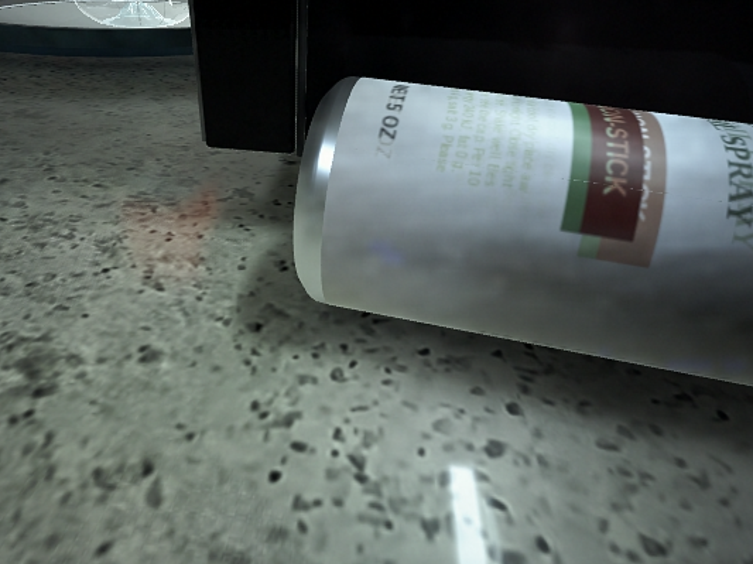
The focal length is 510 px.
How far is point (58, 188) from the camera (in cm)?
17.7
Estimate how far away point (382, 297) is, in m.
0.107
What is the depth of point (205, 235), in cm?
15.7
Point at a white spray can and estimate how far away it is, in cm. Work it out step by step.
Position in the image: (567, 266)
Opposite edges: (537, 344), (567, 102)
Size in pixels = √((567 − 537)² + (344 − 102)²) = 244 px
Physical size ≈ 4.8 cm
Depth = focal length × physical size / size in pixels = 510 × 4.8 / 244 = 10.0 cm
